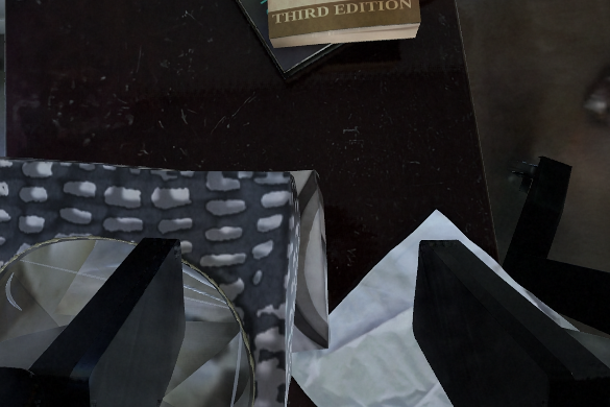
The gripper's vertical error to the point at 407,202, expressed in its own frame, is 2.9 inches down.
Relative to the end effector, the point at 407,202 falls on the right.
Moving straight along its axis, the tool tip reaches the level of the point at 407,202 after 10.8 inches.
